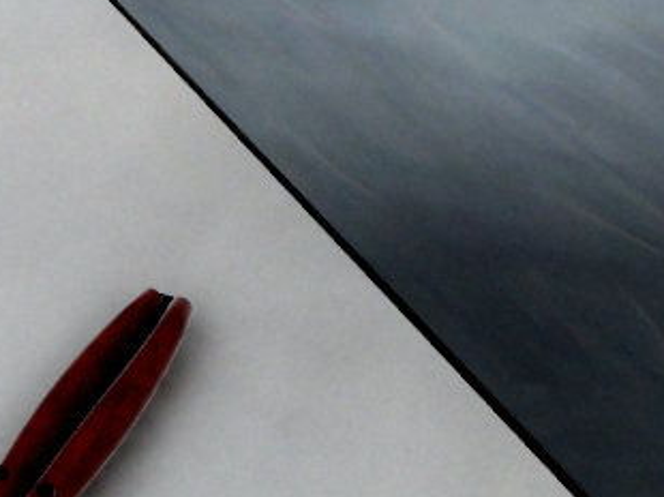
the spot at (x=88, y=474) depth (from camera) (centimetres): 16.4
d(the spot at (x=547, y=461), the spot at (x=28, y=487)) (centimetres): 9.7
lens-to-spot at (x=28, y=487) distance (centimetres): 16.0
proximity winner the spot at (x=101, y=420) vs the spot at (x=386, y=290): spot at (x=101, y=420)
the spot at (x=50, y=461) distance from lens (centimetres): 16.5
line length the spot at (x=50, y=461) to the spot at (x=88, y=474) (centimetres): 0.8
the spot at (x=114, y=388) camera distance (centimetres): 17.5
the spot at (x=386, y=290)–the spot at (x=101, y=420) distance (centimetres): 8.0
